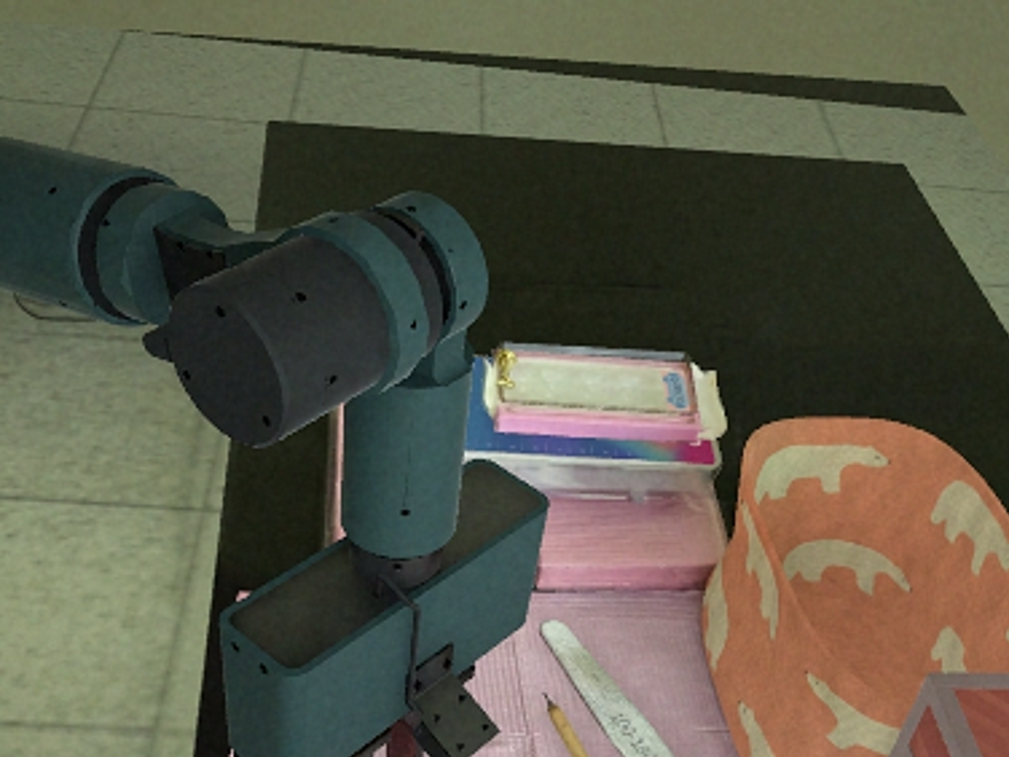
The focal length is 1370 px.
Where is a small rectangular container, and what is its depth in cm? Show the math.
Pixel: (669, 371)
Edge pixels: (510, 371), (695, 384)
Span in the image = √((695 - 510)² + (384 - 371)²) = 185 px
True span ≈ 11.5 cm
Distance = focal length · true span / span in the image = 1370 · 11.5 / 185 = 85.2 cm
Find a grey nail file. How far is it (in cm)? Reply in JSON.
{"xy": [597, 691], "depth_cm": 74.9}
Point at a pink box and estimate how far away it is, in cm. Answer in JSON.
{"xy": [589, 420], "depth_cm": 81.4}
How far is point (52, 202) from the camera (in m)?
0.494
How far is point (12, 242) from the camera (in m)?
0.506
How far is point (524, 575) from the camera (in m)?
0.616
